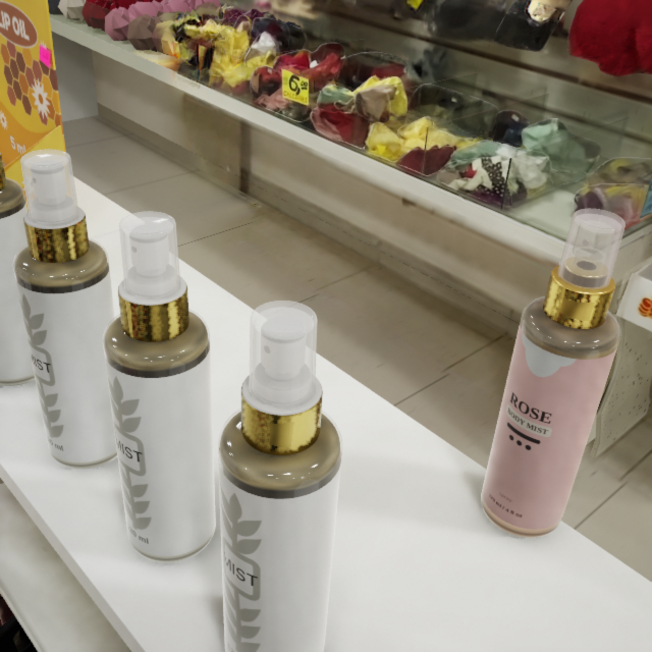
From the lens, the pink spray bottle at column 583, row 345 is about 32 cm away.
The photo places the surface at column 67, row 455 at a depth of 40 cm.
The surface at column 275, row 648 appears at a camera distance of 29 cm.
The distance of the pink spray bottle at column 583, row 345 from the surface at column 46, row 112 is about 45 cm.
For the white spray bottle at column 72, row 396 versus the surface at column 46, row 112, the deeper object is the surface at column 46, row 112.
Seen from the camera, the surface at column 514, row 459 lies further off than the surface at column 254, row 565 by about 9 cm.
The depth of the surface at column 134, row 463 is 32 cm.
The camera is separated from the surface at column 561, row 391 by 33 cm.
